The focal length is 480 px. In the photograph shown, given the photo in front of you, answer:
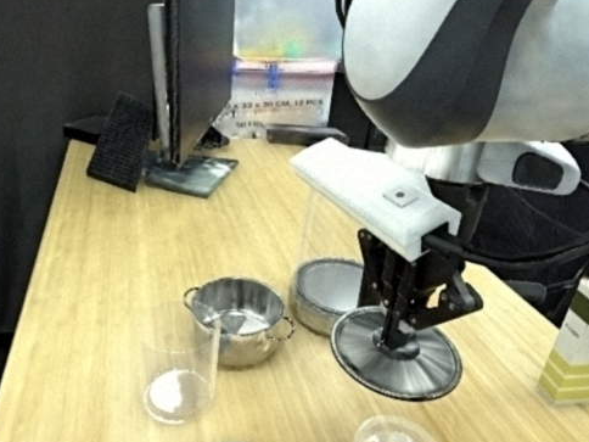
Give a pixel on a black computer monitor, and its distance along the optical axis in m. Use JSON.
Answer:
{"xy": [181, 78], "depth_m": 0.798}

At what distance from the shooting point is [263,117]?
58.34 inches

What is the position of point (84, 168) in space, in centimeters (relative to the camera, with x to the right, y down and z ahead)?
(-48.2, -12.1, 108.3)

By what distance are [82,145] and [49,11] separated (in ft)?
1.154

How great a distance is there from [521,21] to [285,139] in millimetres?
1229

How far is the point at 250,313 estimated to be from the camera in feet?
2.252

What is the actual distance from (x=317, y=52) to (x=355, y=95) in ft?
4.447

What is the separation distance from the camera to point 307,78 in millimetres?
1498

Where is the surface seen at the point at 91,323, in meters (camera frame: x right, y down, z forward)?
(-0.269, 0.135, 0.637)

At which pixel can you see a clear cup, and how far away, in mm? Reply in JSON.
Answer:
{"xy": [167, 362], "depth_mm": 472}

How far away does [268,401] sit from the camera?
560 millimetres

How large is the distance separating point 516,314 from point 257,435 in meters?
0.466

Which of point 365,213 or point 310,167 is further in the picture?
point 310,167

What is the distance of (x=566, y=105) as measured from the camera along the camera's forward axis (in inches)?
8.32

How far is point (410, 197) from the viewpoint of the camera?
0.292 metres

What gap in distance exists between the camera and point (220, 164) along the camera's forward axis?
3.845ft

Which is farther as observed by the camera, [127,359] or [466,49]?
[127,359]

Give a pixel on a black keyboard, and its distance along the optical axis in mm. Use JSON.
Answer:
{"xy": [122, 136], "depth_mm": 1122}

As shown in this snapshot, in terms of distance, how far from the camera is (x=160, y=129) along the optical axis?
1.057 m

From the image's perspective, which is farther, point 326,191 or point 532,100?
point 326,191
